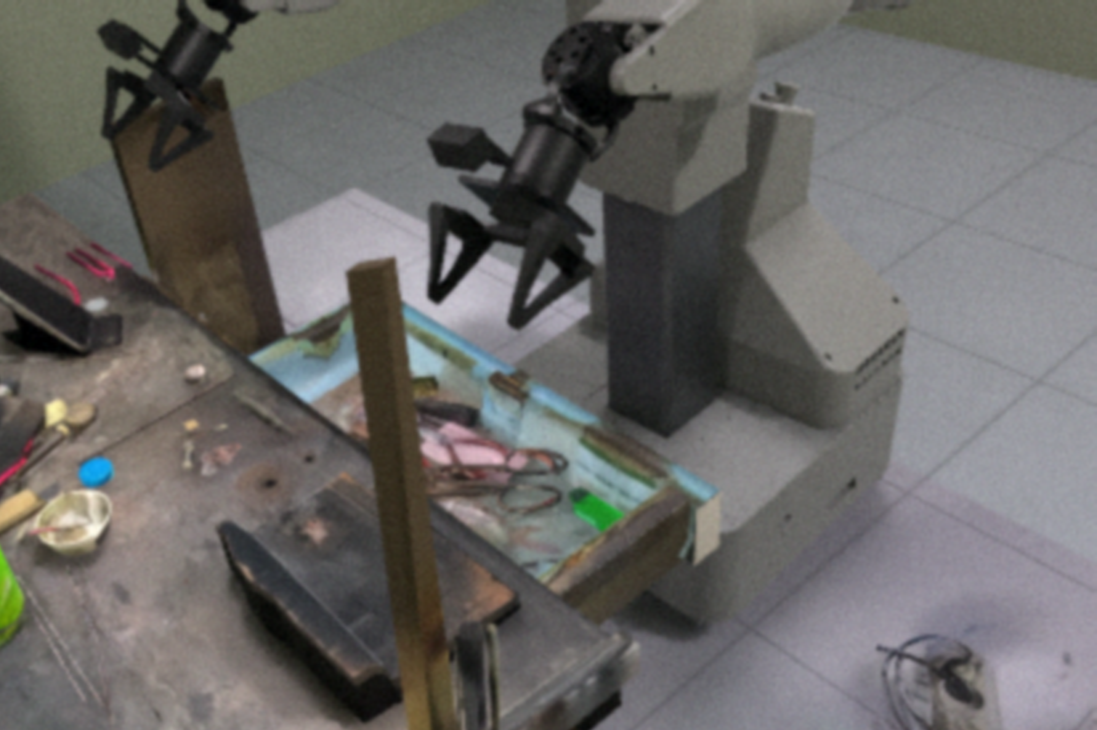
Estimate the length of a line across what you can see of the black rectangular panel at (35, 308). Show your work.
Actual size ≈ 7.7 cm
Opposite edges: (17, 344), (47, 286)
Size in the image = √((47 - 17)² + (344 - 286)²) = 65 px
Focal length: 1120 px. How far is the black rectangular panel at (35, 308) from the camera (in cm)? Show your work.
Distance = focal length × actual size / size in the image = 1120 × 7.7 / 65 = 132.7 cm
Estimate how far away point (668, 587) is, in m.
1.652
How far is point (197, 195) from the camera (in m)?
1.547
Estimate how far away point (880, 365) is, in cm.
165.3
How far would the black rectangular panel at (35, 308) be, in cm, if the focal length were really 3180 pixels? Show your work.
Distance = focal length × actual size / size in the image = 3180 × 7.7 / 65 = 376.7 cm
